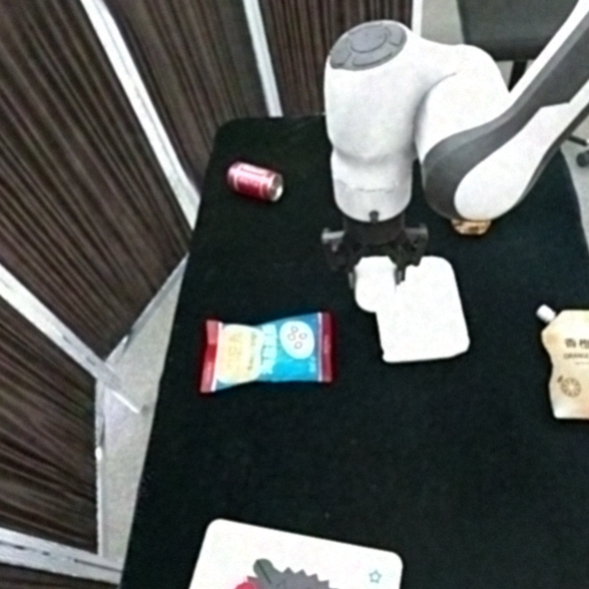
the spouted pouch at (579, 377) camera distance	66.9 cm
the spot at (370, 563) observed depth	59.9 cm
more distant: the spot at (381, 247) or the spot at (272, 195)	The spot at (272, 195)
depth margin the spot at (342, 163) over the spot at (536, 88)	15.7 cm
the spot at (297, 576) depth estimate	60.6 cm
